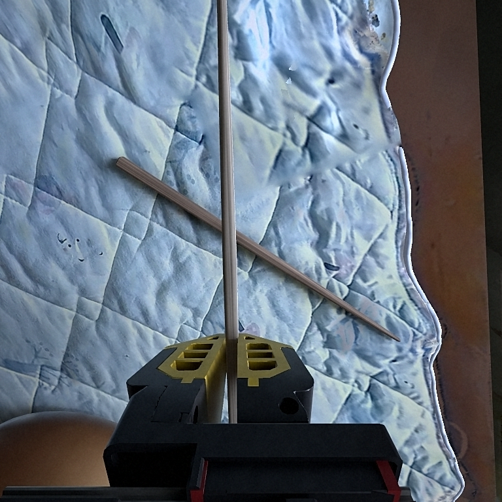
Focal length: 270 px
[request] For alignment with the wooden chopstick at (257,249), how should the TCP move across and up or down in its own frame? Measure in cm.
[reply] Right: 1.4 cm / up: 4.0 cm.
[request] Approach-axis distance from fingertips to the wooden chopstick at (257,249), please. Measure in cm.
[reply] 4.7 cm.
